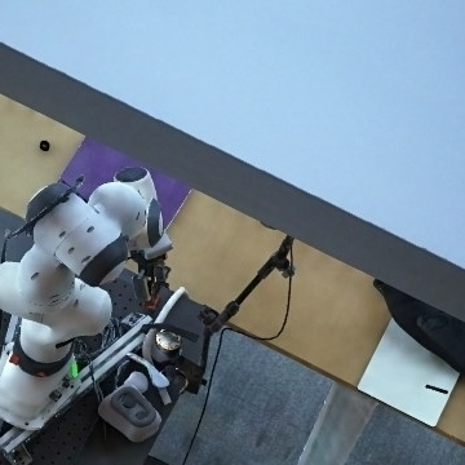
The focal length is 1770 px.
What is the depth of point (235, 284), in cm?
422.7
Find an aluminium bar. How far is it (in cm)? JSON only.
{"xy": [136, 344], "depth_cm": 395.4}
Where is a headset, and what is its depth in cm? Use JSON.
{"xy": [125, 416], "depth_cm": 383.7}
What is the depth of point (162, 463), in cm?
473.7
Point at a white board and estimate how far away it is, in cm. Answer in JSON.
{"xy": [398, 355], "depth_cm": 417.4}
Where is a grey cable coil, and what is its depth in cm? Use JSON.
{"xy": [83, 355], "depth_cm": 393.7}
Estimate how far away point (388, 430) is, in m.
4.893
